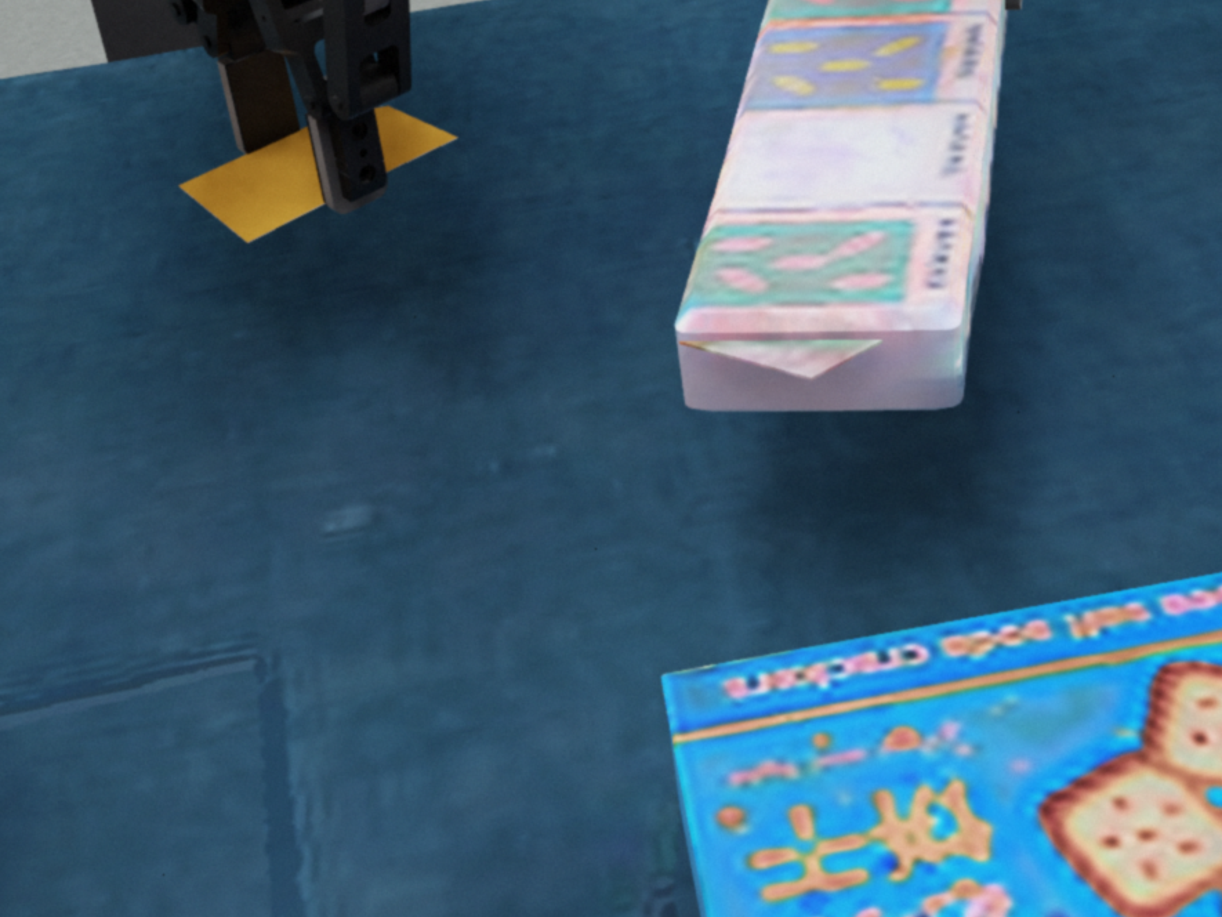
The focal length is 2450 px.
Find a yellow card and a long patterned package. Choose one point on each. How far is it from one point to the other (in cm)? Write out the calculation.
Yellow card: at (264, 195), depth ~ 82.6 cm
Long patterned package: at (844, 142), depth ~ 74.8 cm
Gap across the image ~ 19.2 cm
Depth gap = 82.6 - 74.8 = 7.8 cm
Straight-line distance = sqrt(gap across the image**2 + depth gap**2) = sqrt(19.2**2 + 7.8**2) = 20.7 cm
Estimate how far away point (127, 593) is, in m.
0.765
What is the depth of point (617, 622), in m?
0.731
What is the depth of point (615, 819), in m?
0.666
